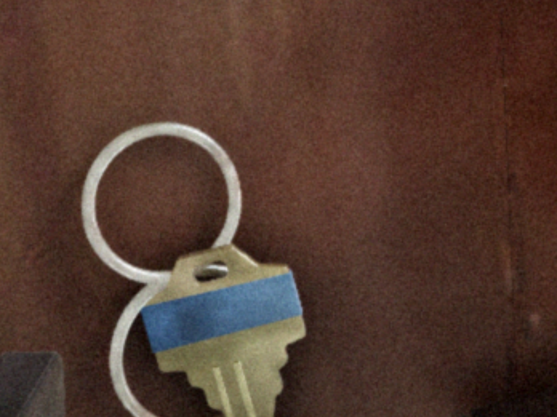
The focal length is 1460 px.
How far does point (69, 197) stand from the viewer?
21.1 centimetres

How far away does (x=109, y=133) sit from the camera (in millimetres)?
211

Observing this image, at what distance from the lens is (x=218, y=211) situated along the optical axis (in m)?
0.218

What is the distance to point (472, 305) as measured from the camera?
0.769ft

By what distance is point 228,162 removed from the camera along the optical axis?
8.42 inches

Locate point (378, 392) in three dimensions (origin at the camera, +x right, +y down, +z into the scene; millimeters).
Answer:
(16, 29, 232)

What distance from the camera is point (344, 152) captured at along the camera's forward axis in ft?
0.730

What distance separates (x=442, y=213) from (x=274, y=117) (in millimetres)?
32

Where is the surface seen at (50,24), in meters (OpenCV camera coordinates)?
(-0.032, -0.026, 0.205)

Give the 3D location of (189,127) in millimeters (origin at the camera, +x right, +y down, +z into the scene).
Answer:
(-13, -12, 212)

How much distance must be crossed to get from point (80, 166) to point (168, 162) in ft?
0.042

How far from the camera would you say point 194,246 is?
0.218 metres

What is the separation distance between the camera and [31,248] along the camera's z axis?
21.1cm

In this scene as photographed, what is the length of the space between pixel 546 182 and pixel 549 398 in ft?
0.113

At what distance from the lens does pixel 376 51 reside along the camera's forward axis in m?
0.221

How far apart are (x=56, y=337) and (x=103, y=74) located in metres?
0.039
